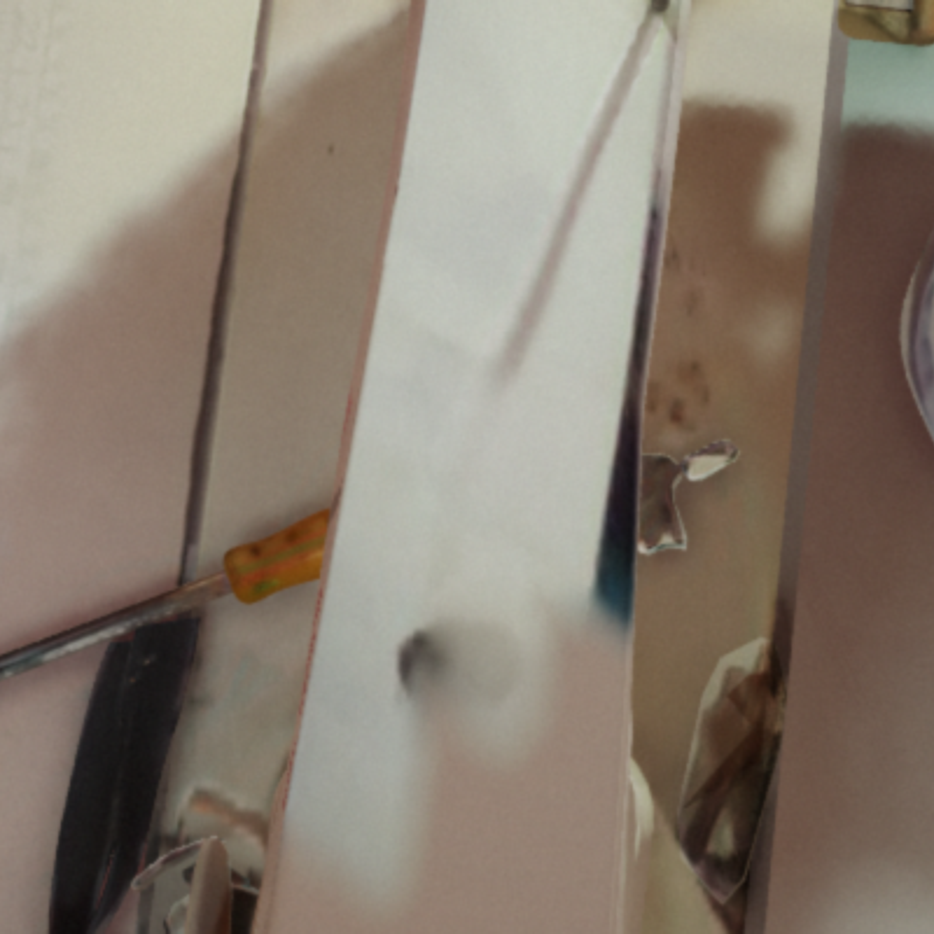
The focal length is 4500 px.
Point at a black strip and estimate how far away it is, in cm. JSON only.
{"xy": [124, 687], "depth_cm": 133.8}
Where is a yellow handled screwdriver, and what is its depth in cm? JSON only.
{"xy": [258, 561], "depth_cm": 134.1}
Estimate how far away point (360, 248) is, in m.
1.39
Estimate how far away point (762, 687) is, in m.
1.35
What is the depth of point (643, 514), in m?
1.36
